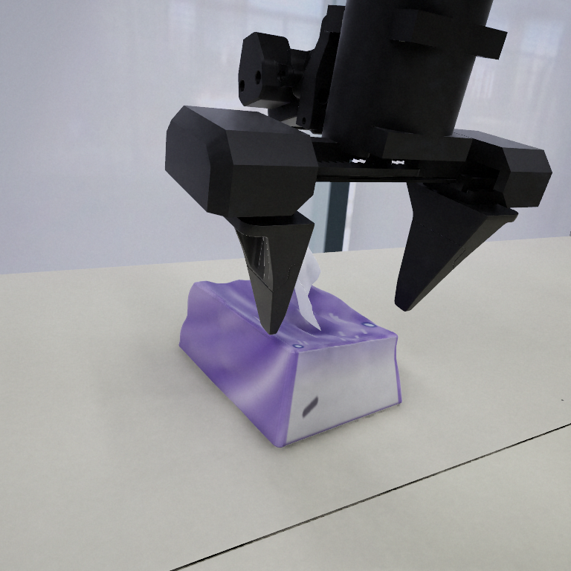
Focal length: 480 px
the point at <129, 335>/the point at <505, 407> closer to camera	The point at <505, 407>.
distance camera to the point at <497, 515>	213 mm.
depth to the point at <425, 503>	217 mm.
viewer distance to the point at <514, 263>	656 mm.
